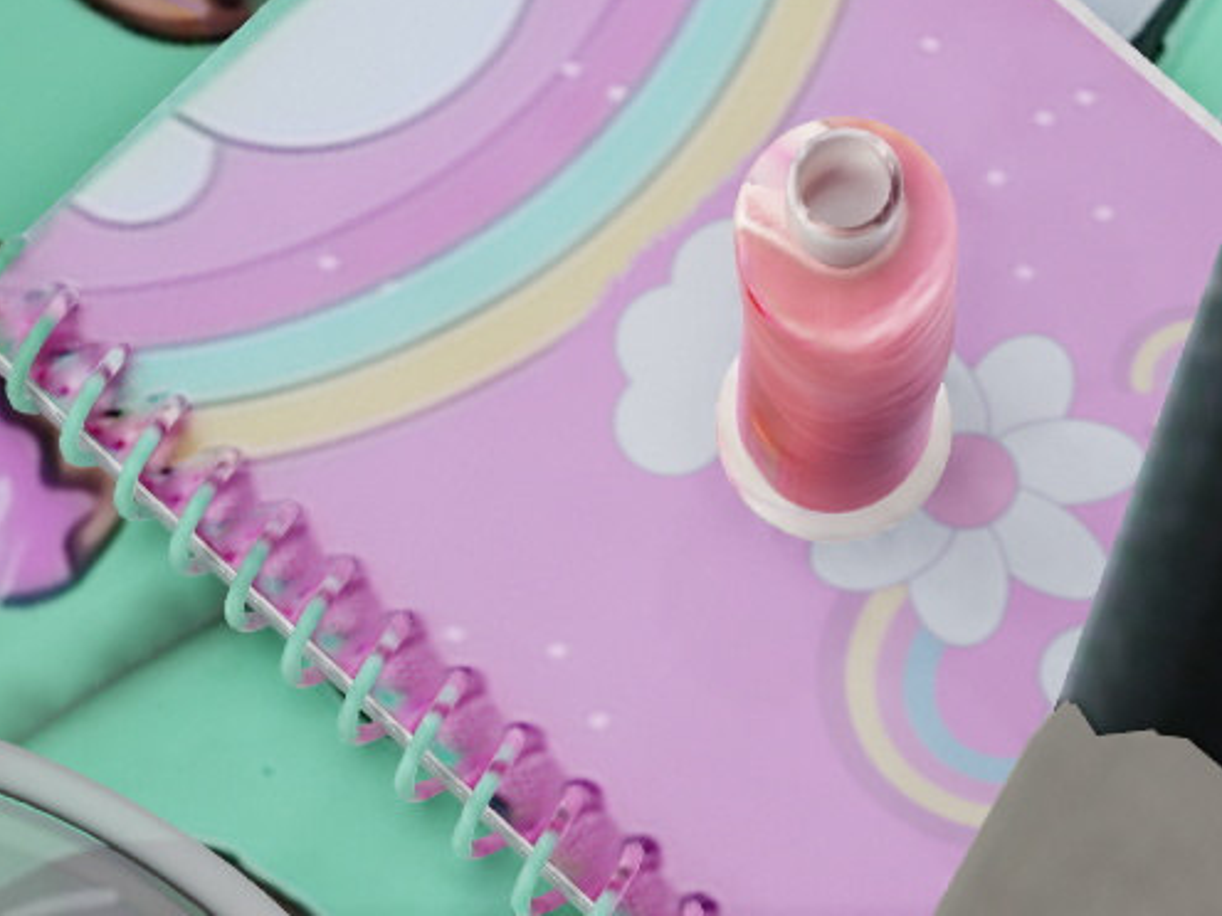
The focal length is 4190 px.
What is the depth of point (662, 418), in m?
0.424
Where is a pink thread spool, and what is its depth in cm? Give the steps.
Location: (796, 406)
Edge pixels: (743, 326), (955, 333)
Span in pixels = √((955 - 743)² + (333 - 326)²) = 212 px
Actual span ≈ 1.9 cm
Depth = focal length × actual span / span in pixels = 4190 × 1.9 / 212 = 37.6 cm
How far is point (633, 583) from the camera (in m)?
0.418
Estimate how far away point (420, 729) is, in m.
0.408
